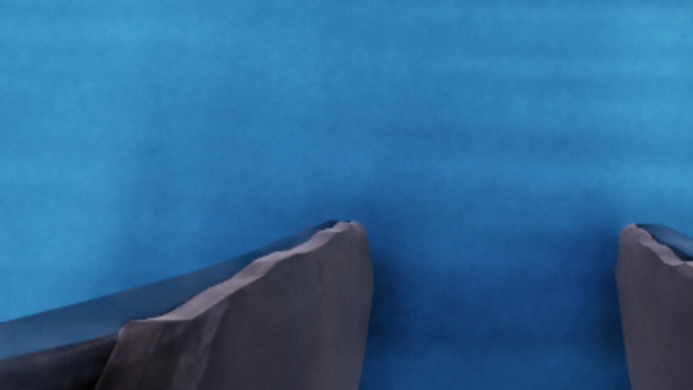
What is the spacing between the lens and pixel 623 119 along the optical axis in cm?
11.9

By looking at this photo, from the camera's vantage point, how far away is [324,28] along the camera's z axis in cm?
13.0

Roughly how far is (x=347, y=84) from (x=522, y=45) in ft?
0.091

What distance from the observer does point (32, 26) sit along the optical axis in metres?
0.142

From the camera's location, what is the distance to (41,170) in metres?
0.135

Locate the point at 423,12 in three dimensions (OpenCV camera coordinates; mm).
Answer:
(12, -29, 128)

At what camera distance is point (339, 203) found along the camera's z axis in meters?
0.125

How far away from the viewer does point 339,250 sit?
3.79 inches

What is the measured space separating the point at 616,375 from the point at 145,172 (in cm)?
7.5

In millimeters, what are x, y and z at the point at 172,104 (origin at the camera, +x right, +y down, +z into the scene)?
(-26, -14, 131)

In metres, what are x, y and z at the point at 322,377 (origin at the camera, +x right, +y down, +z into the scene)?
(-0.002, 0.019, 0.090)

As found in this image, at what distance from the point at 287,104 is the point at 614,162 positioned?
5.0 centimetres

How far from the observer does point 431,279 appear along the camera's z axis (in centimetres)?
12.0

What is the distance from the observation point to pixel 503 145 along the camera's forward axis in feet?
0.401

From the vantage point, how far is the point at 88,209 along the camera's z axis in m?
0.131
